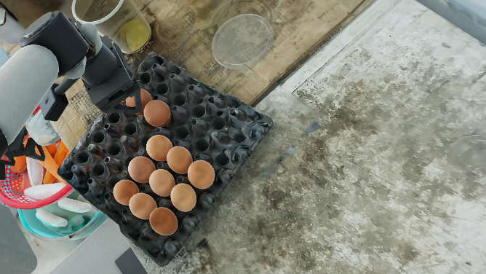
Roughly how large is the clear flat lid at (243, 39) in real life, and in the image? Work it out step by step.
Real size ≈ 11.2 cm
Edges: (220, 64), (265, 18)
Size in the image = sqrt((265 - 220)^2 + (64 - 18)^2) = 64 px
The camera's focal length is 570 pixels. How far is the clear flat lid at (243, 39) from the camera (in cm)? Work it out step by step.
Distance from the camera = focal length * real size / size in the image = 570 * 11.2 / 64 = 99.8 cm
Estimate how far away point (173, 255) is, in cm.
85.1
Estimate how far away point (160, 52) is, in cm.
108.2
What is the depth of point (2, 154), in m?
0.577
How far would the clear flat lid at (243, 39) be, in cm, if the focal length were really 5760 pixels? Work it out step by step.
Distance from the camera = focal length * real size / size in the image = 5760 * 11.2 / 64 = 1008.0 cm
